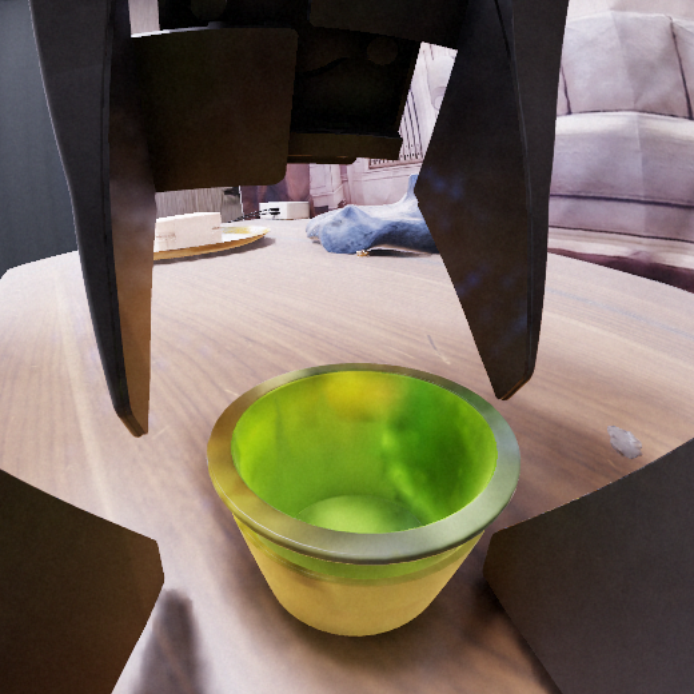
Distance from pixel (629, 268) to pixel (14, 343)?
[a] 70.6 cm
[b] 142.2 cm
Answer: [a] 70.6 cm
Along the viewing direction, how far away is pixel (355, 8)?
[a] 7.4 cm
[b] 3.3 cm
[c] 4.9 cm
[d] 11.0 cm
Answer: [a] 7.4 cm
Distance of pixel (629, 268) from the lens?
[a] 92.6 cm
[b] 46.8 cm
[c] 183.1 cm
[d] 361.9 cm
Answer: [b] 46.8 cm
